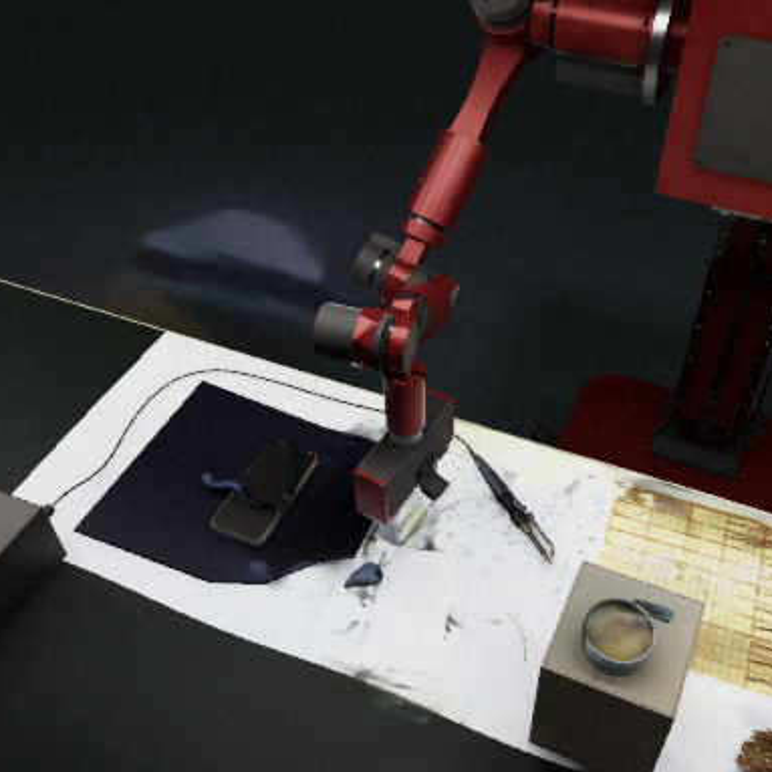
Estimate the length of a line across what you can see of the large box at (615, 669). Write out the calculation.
Actual span ≈ 21.4 cm
Opposite edges: (582, 763), (646, 582)
Apparent span = √((646 − 582)² + (763 − 582)²) = 192 px
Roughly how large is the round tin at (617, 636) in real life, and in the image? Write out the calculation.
Actual span ≈ 7.7 cm
Opposite edges: (617, 599), (617, 676)
Apparent span = 676 − 599 = 77 px
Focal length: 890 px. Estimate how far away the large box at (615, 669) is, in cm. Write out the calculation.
Distance from the camera = focal length × actual span ÷ apparent span = 890 × 21.4 ÷ 192 = 99.2 cm
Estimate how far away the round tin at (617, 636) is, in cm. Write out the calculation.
Distance from the camera = focal length × actual span ÷ apparent span = 890 × 7.7 ÷ 77 = 89.0 cm
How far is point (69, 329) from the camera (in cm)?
147.0
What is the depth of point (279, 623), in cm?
109.5
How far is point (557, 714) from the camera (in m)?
0.92
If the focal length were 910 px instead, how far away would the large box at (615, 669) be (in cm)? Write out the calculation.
Distance from the camera = focal length × actual span ÷ apparent span = 910 × 21.4 ÷ 192 = 101.4 cm
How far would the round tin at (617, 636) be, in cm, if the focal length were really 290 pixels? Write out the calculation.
Distance from the camera = focal length × actual span ÷ apparent span = 290 × 7.7 ÷ 77 = 29.0 cm
